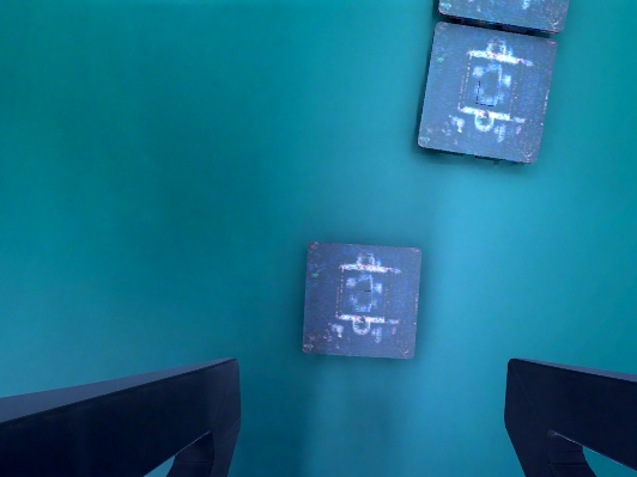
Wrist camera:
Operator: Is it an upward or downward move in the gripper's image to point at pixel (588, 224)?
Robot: up
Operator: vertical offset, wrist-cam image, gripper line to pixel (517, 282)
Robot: 7mm up
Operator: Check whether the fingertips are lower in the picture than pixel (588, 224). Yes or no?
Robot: yes
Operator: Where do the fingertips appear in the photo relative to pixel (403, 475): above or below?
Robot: above
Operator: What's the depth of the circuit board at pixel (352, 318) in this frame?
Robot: approximately 122mm
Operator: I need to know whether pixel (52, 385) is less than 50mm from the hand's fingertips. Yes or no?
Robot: no
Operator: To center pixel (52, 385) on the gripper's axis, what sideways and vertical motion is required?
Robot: 111mm left, 31mm down
